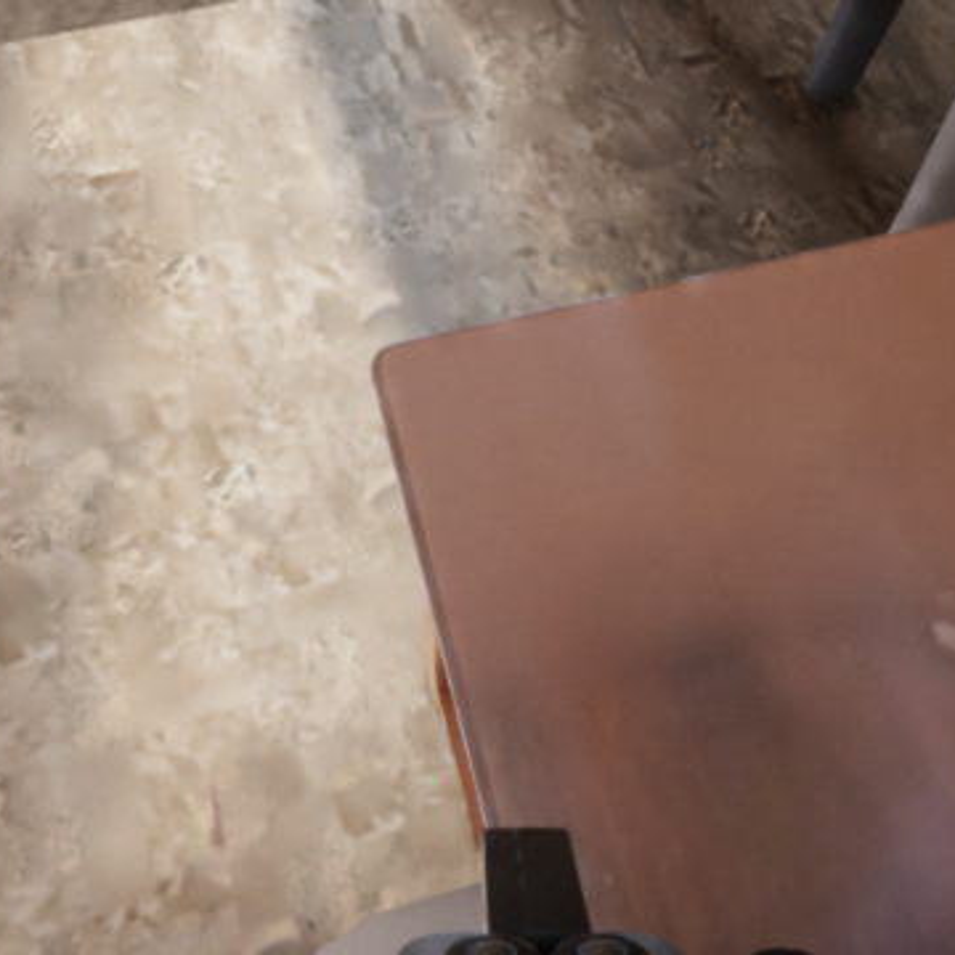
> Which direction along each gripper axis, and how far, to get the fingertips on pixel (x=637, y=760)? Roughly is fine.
7 cm right; 8 cm down; 34 cm forward
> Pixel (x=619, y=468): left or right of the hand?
right
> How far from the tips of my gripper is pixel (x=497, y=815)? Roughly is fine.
35 cm
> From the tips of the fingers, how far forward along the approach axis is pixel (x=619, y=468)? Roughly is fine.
42 cm
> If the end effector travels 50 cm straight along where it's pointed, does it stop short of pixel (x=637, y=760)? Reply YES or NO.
NO
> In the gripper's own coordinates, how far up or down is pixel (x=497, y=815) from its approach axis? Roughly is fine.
10 cm down
